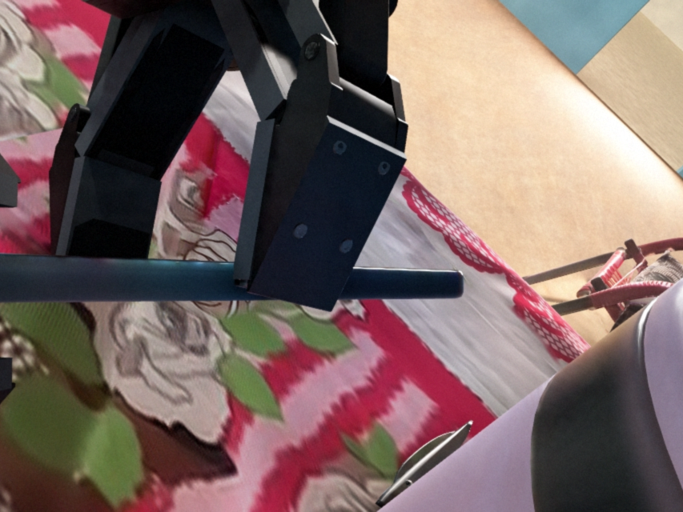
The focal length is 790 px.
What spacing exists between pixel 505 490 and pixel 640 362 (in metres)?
0.02

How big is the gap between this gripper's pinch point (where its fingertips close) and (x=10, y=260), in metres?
0.03

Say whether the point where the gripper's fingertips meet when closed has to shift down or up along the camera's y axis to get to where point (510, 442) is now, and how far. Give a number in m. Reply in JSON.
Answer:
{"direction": "down", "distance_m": 0.019}

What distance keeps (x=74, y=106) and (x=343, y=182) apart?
0.12 metres

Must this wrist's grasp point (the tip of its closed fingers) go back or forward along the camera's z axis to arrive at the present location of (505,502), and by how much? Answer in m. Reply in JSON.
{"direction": "back", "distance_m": 0.065}

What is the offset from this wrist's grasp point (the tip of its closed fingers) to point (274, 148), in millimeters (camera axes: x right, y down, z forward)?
(64, -29, 15)

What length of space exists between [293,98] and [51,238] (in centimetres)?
10.4

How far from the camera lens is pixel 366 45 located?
178mm

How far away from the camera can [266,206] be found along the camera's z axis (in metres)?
0.17

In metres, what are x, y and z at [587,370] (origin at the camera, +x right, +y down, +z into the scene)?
(0.030, 0.014, 0.098)

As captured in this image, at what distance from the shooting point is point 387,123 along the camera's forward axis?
0.583ft

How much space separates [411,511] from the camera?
0.368 feet

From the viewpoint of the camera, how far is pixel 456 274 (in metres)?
0.23

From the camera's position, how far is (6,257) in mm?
136

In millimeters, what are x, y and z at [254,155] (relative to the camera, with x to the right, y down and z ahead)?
(-19, -22, 176)

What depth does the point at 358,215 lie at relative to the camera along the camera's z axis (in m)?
0.18

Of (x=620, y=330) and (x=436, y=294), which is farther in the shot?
(x=436, y=294)

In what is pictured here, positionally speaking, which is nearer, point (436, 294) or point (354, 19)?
point (354, 19)

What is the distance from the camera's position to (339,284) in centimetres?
18.4

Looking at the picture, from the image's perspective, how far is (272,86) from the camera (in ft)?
0.58

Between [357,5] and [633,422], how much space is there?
4.89 inches

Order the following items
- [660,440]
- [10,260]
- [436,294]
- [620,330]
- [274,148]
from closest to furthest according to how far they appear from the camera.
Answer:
[660,440], [620,330], [10,260], [274,148], [436,294]

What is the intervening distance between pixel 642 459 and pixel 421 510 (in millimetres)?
39

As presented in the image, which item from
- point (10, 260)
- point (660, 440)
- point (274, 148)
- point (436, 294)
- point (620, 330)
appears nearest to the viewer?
point (660, 440)

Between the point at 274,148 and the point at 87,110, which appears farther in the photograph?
the point at 87,110

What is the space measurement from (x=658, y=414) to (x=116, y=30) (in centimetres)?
21.4

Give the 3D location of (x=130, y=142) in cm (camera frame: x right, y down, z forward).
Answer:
(-6.3, -3.4, 23.7)
